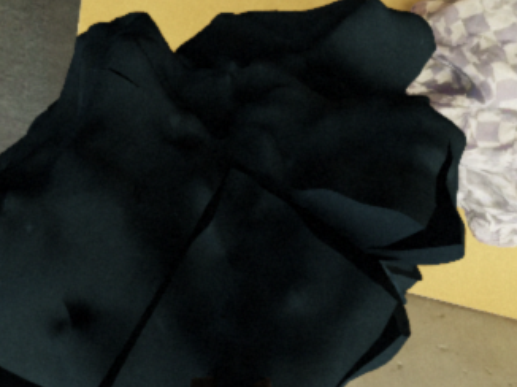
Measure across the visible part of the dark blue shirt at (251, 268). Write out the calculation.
True span ≈ 15.7 cm
Endpoints: (61, 91), (364, 372)
Apparent span = √((364 - 61)² + (372 - 91)²) = 413 px
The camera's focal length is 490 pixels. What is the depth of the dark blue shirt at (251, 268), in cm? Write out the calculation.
Distance = focal length · true span / apparent span = 490 · 15.7 / 413 = 18.6 cm
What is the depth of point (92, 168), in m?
0.136
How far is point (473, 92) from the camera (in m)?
0.345
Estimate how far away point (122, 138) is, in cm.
15.1
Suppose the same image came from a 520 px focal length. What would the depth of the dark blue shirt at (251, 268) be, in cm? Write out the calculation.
Distance = focal length · true span / apparent span = 520 · 15.7 / 413 = 19.8 cm
